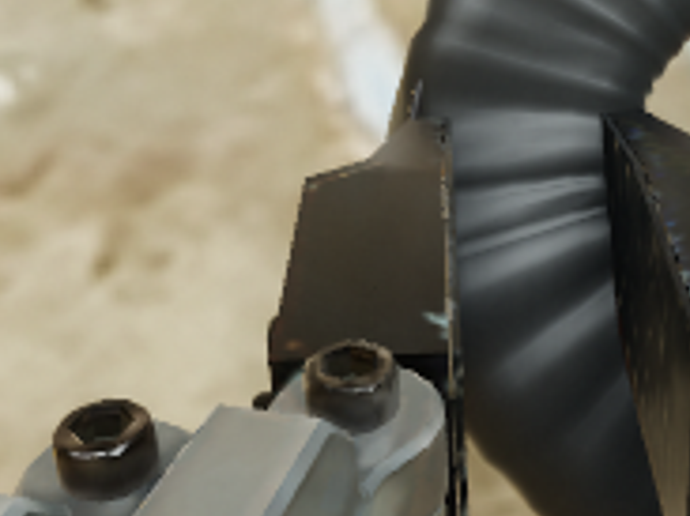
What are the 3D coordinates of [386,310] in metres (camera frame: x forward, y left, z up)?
(0.080, -0.003, -0.003)

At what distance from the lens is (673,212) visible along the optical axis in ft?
0.288

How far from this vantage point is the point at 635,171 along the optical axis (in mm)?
94

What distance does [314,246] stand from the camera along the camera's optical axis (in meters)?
0.088

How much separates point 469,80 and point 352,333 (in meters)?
0.045

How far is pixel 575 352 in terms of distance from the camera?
0.361ft

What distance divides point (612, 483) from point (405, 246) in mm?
37

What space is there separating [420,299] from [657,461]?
25 mm

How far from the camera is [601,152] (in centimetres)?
11.3

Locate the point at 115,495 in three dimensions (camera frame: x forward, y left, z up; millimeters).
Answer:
(63, 11, -12)

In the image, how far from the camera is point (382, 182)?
96 mm

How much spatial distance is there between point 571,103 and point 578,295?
1.8cm

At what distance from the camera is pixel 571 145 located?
114mm

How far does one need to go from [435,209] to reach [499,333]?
0.024m

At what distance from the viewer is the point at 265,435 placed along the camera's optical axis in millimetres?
56

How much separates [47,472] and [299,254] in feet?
0.088

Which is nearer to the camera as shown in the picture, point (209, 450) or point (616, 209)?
point (209, 450)

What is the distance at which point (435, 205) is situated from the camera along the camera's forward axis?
9.2cm

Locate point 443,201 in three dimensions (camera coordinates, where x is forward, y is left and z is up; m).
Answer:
(0.093, -0.008, 0.004)
